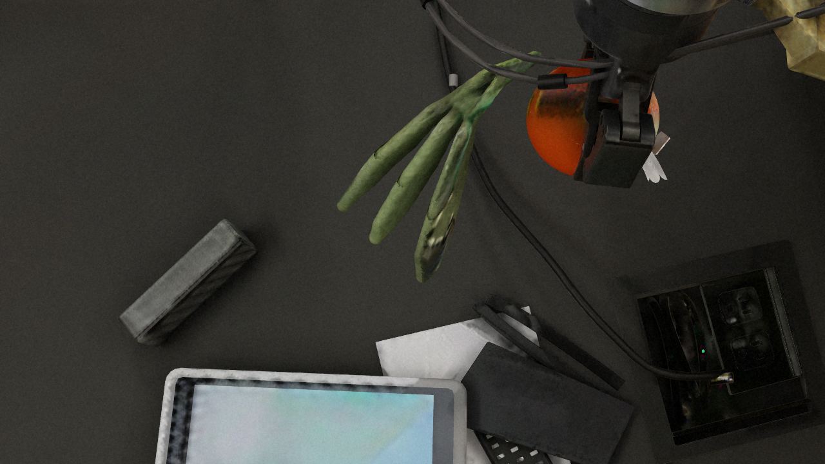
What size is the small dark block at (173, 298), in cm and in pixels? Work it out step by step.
True size ≈ 13.1 cm
Edges: (132, 337), (243, 233)
Size in pixels = sqrt((243 - 132)^2 + (337 - 233)^2) = 152 px
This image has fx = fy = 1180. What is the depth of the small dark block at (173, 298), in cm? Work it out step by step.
Distance = focal length * true size / size in pixels = 1180 * 13.1 / 152 = 101.7 cm
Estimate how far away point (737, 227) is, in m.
1.03
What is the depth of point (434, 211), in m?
0.73
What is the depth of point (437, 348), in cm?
103.7
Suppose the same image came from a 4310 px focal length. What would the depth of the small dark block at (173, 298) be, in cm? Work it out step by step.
Distance = focal length * true size / size in pixels = 4310 * 13.1 / 152 = 371.5 cm
